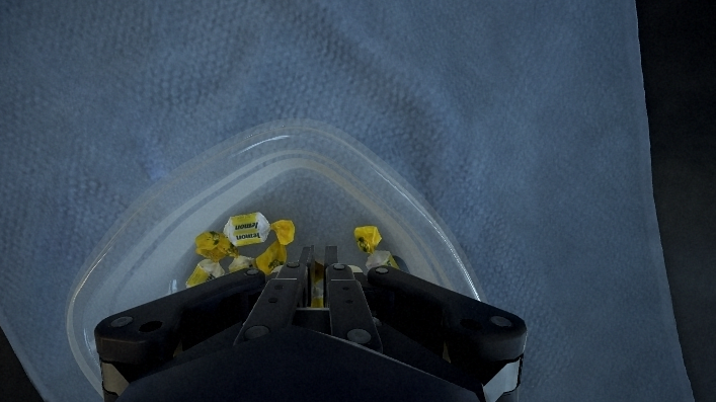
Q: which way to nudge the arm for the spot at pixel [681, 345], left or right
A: Right
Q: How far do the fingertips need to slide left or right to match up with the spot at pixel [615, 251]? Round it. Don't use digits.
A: Seven inches to the right
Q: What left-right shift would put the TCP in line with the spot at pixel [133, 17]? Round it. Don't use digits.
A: Four inches to the left
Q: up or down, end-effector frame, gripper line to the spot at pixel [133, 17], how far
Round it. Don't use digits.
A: Five inches up
